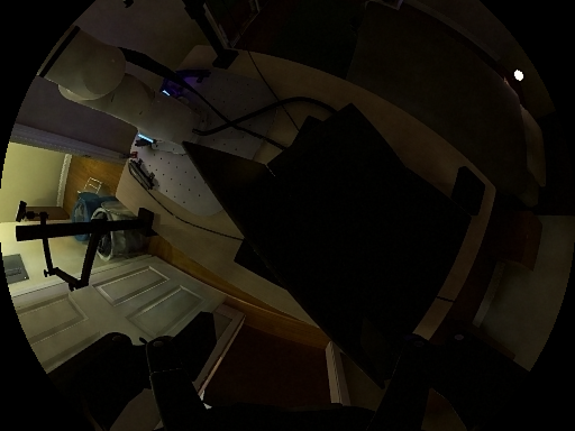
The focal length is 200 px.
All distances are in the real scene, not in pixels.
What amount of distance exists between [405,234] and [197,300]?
1.381 m

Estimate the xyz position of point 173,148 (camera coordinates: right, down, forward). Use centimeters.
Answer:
(-33.5, -19.7, 49.6)

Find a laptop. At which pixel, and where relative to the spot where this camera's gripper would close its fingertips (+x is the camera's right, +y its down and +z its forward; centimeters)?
[355, 193], offset (13.0, -10.8, 25.5)

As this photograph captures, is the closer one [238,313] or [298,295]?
[298,295]

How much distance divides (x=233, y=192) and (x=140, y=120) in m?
0.433

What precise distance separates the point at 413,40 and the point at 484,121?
0.753 m

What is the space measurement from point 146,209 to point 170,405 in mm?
659

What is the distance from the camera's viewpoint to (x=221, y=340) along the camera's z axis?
1074 millimetres

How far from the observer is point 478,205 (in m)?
0.392

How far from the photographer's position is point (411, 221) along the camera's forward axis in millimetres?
354

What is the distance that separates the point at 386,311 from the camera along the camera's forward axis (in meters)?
0.378

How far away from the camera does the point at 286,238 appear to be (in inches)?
8.46

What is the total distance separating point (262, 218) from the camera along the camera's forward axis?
19.6cm

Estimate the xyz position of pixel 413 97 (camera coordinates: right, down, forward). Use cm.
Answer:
(72.4, -67.9, 83.5)

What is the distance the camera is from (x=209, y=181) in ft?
0.515

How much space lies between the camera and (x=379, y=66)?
850 millimetres

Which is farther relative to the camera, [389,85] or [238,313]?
[238,313]

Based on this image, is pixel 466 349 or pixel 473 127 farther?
pixel 473 127
